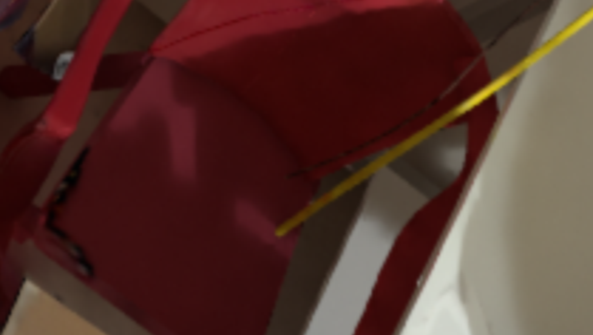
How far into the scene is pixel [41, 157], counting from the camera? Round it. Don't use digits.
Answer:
Four hundred seventy-eight centimetres.
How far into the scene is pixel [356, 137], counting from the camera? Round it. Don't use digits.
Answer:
Five hundred six centimetres.
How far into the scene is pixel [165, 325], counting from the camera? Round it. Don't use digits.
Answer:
Four hundred ninety-one centimetres.
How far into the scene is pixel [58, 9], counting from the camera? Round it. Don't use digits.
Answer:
Four hundred ninety-six centimetres.
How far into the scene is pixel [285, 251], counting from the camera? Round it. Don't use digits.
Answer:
Five hundred six centimetres.
